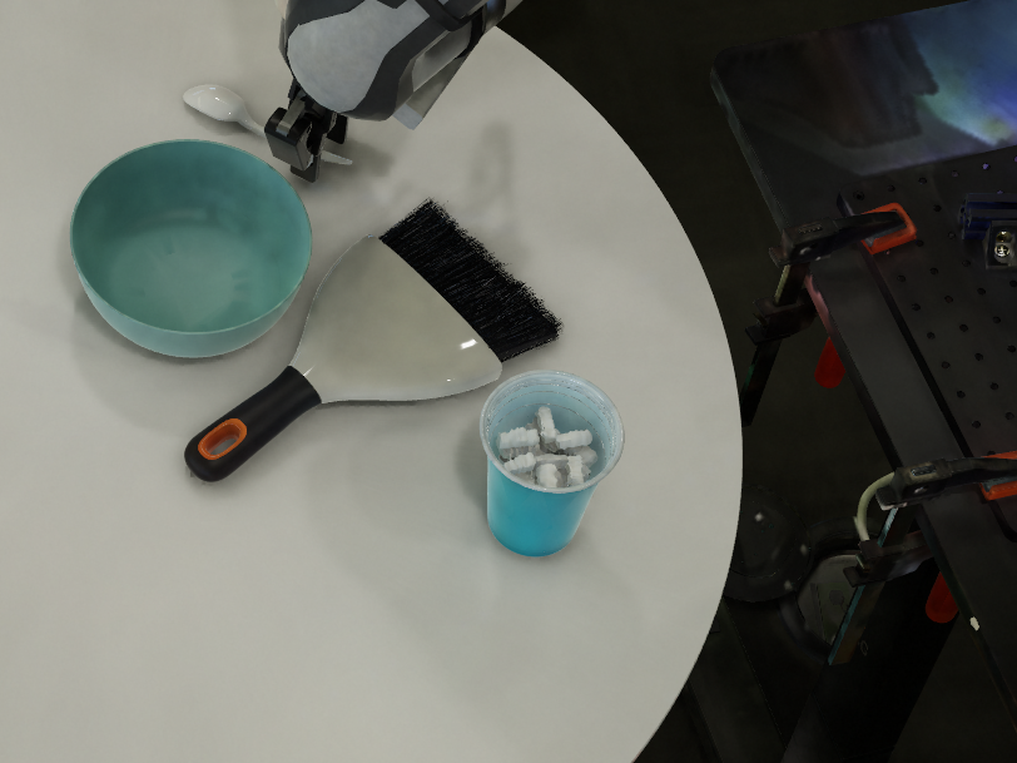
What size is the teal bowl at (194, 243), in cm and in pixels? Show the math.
True size ≈ 17.1 cm
Edges: (71, 248), (311, 248)
Apparent size = 311 − 71 = 240 px
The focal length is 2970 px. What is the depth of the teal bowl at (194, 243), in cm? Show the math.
Depth = focal length × true size ÷ apparent size = 2970 × 17.1 ÷ 240 = 211.6 cm
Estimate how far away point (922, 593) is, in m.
2.23
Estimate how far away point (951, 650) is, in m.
2.90
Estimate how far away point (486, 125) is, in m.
2.25
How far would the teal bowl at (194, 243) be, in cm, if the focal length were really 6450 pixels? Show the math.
Depth = focal length × true size ÷ apparent size = 6450 × 17.1 ÷ 240 = 459.6 cm
